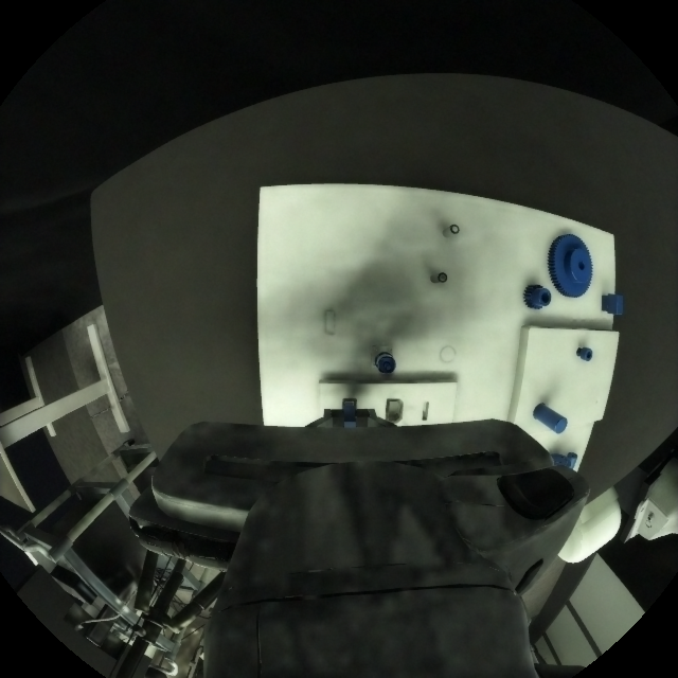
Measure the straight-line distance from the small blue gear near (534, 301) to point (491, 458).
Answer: 159 millimeters
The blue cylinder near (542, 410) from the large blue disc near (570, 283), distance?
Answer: 124 millimeters
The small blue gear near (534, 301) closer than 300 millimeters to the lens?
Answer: yes
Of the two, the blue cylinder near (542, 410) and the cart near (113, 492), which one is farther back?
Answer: the cart
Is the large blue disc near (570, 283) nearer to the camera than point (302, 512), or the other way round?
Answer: point (302, 512)
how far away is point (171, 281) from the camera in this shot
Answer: 225 millimeters
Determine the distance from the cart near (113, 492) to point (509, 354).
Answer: 1251 millimeters
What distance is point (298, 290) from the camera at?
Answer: 220 millimeters
